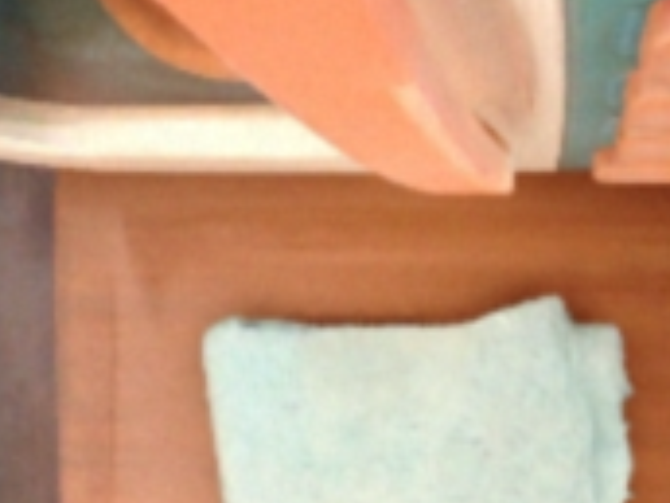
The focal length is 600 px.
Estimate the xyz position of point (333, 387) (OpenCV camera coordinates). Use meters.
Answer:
(0.001, 0.041, 0.177)

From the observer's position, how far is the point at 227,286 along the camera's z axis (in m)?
0.202

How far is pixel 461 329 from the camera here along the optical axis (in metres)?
0.165

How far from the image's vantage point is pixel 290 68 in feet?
0.244

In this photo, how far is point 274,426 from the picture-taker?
182 millimetres

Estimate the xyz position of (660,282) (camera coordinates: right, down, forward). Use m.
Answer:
(0.092, 0.009, 0.155)

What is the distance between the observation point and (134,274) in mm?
213

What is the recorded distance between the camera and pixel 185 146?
18.4 centimetres

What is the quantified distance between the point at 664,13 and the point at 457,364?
0.362 feet

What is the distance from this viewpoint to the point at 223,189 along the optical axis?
205 millimetres

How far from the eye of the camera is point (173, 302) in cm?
20.7
